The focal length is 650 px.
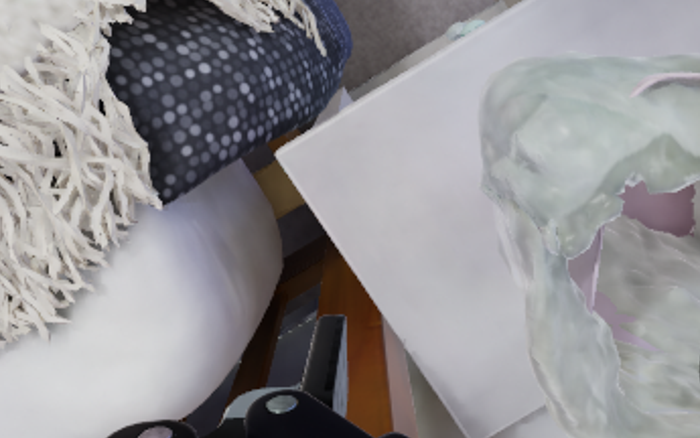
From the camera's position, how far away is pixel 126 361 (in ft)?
1.602

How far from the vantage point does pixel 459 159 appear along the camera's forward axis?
52.0 cm

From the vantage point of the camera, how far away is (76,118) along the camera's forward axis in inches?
17.27

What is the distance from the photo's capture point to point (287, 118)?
1.860 ft

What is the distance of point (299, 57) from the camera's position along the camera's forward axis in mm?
576

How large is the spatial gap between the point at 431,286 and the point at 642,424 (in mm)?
291

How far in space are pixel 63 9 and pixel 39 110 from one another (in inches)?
2.75

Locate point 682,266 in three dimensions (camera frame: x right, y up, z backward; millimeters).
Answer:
(240, -34, -442)

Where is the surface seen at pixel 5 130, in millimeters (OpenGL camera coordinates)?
(-207, 54, -433)

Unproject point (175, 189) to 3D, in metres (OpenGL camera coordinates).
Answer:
(-0.126, 0.022, -0.508)

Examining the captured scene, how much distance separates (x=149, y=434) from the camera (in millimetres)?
103

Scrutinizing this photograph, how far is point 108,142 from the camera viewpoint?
0.453m

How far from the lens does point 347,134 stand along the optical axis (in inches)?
20.33

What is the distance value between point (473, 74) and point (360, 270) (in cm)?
18.5

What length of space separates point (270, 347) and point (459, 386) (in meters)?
0.217

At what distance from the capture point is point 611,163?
230mm
